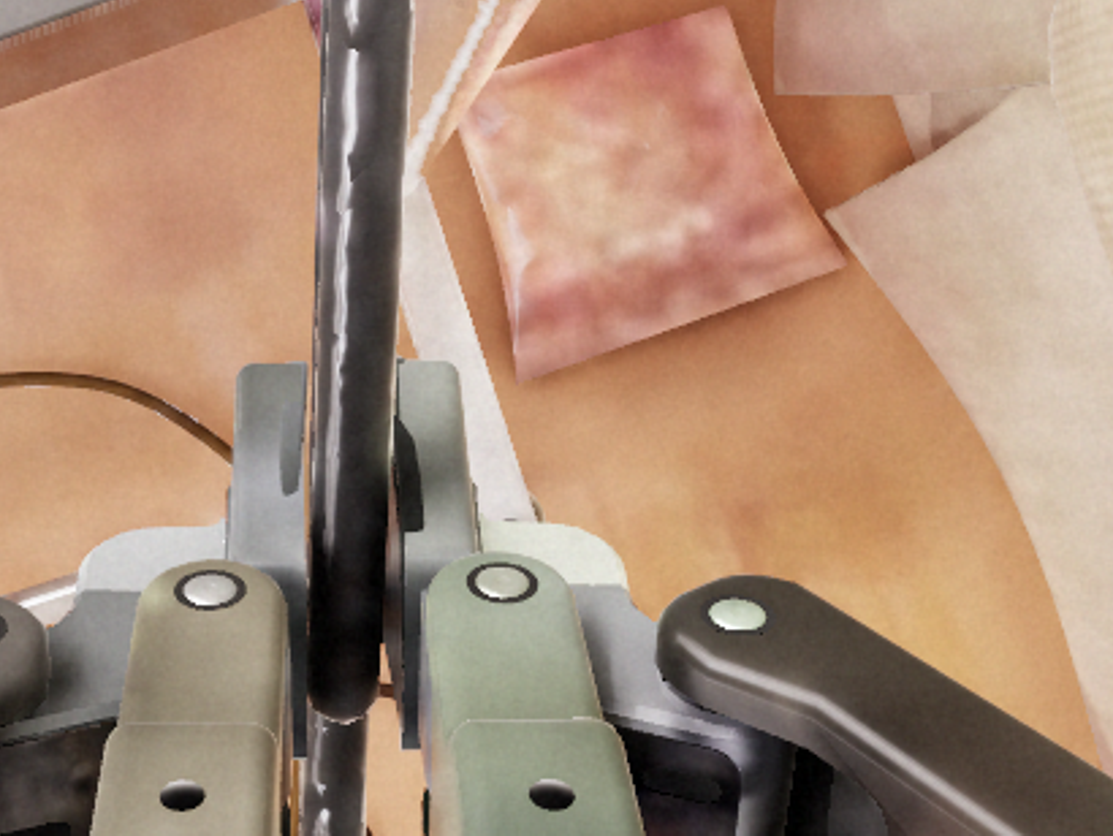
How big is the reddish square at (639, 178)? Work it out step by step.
True span ≈ 13.1 cm
Endpoints: (491, 232), (773, 131)
Span in the image = √((773 − 491)² + (232 − 131)²) = 300 px
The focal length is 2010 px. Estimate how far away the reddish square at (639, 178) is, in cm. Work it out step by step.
Depth = focal length × true span ÷ span in the image = 2010 × 13.1 ÷ 300 = 87.8 cm
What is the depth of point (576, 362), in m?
0.906
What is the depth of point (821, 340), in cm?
92.0
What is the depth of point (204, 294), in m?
0.921
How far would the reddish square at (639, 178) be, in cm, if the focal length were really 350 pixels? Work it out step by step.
Depth = focal length × true span ÷ span in the image = 350 × 13.1 ÷ 300 = 15.3 cm
